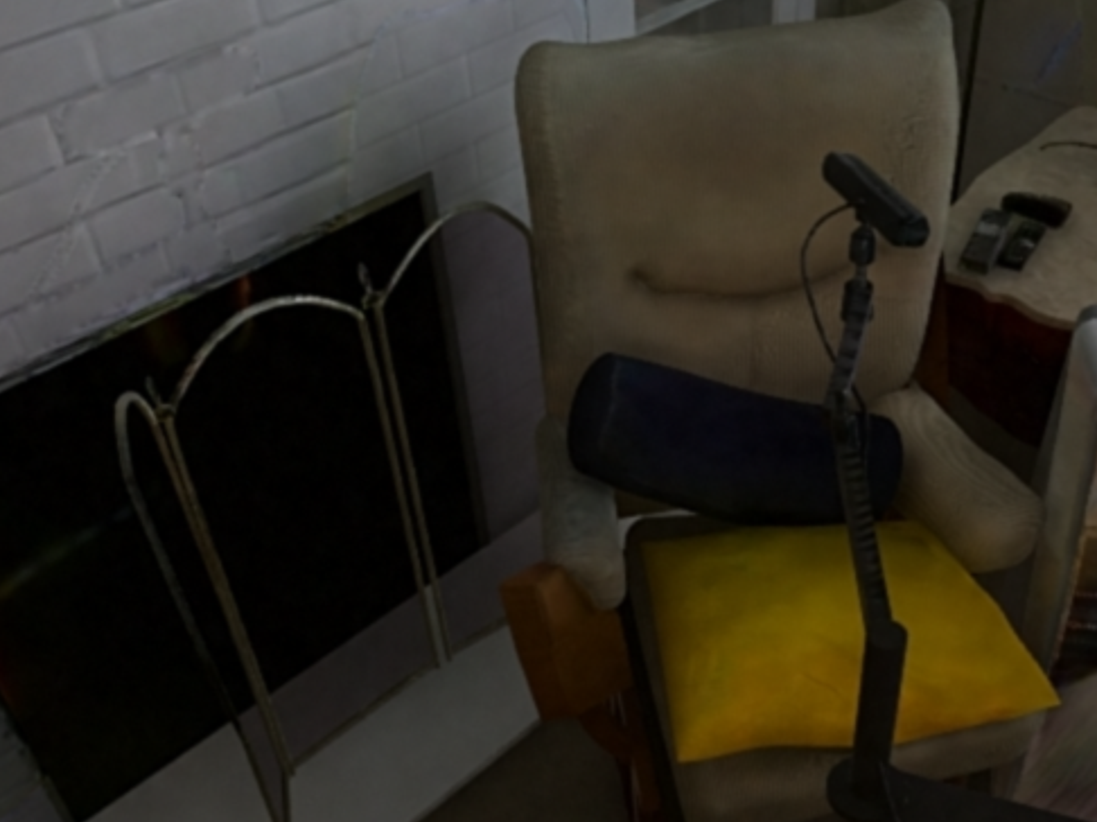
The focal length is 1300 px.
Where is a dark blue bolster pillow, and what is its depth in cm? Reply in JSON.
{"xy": [648, 446], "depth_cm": 164.0}
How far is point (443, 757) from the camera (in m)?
2.134
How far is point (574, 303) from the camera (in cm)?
173.9
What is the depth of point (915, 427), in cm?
178.4
